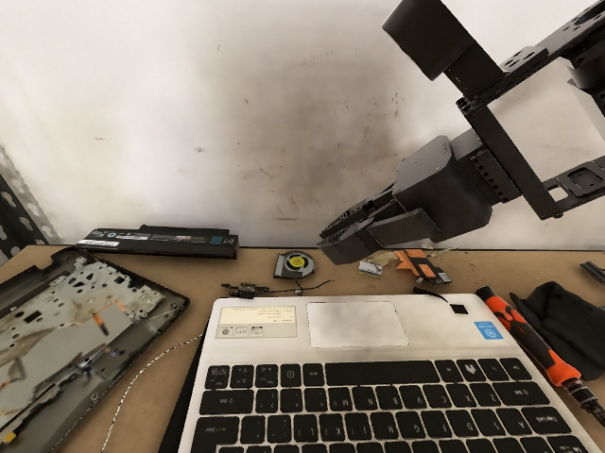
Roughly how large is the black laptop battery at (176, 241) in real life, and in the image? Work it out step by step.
Real size: about 21.0 cm
Edge pixels: (85, 237), (238, 244)
Size in the image = sqrt((238 - 85)^2 + (244 - 237)^2) = 153 px
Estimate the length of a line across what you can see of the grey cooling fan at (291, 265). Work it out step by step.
Real size: about 4.9 cm
Edge pixels: (277, 260), (313, 274)
Size in the image = sqrt((313 - 277)^2 + (274 - 260)^2) = 39 px
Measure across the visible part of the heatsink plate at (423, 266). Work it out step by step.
Real size: about 7.6 cm
Edge pixels: (393, 251), (448, 283)
Size in the image = sqrt((448 - 393)^2 + (283 - 251)^2) = 64 px
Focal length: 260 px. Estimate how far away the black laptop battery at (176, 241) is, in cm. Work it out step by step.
Distance from the camera = focal length * real size / size in the image = 260 * 21.0 / 153 = 35.7 cm
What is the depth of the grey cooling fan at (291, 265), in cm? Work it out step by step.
Distance from the camera = focal length * real size / size in the image = 260 * 4.9 / 39 = 32.7 cm
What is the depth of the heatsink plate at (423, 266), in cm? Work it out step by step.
Distance from the camera = focal length * real size / size in the image = 260 * 7.6 / 64 = 30.9 cm
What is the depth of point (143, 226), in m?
0.383
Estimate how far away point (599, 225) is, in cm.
34.9
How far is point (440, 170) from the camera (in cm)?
17.7
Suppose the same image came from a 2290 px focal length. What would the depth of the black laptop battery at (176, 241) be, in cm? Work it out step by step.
Distance from the camera = focal length * real size / size in the image = 2290 * 21.0 / 153 = 314.3 cm
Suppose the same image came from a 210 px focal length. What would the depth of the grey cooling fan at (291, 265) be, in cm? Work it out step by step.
Distance from the camera = focal length * real size / size in the image = 210 * 4.9 / 39 = 26.4 cm
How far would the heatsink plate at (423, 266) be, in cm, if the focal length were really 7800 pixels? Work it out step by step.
Distance from the camera = focal length * real size / size in the image = 7800 * 7.6 / 64 = 926.2 cm
